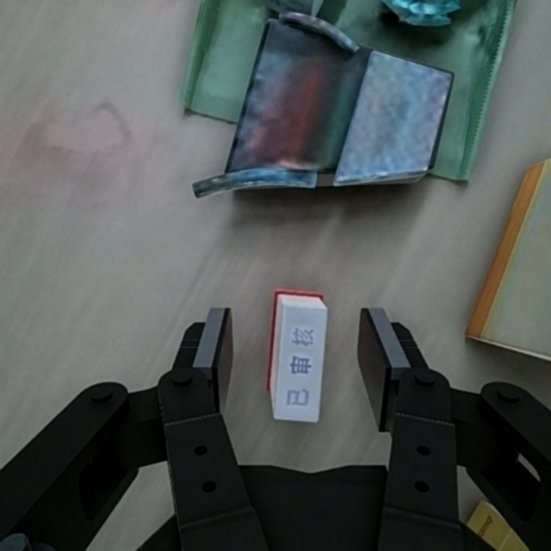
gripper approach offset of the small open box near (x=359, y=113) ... 4.0 cm
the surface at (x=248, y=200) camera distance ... 20.2 cm
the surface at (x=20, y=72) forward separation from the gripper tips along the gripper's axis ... 8.1 cm
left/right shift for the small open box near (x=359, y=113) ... right: 2.3 cm
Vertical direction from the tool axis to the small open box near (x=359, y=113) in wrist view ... up
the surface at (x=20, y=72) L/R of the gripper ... left
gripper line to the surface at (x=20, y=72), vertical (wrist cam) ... up: 8.1 cm
